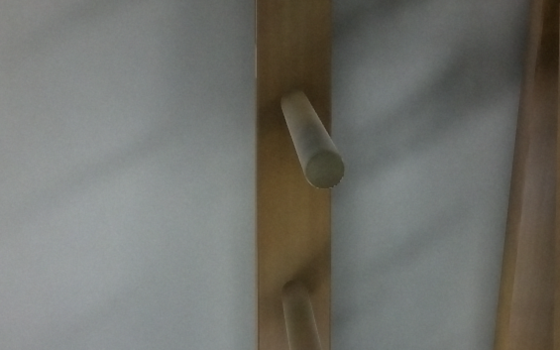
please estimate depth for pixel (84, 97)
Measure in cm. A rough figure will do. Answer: 27
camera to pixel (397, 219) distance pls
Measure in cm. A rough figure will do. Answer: 29
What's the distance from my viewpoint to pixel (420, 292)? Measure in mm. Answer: 296
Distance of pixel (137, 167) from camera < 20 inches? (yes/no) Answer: Yes.
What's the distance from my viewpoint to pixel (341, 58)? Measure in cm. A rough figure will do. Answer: 27
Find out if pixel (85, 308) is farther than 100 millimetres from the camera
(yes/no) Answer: Yes.
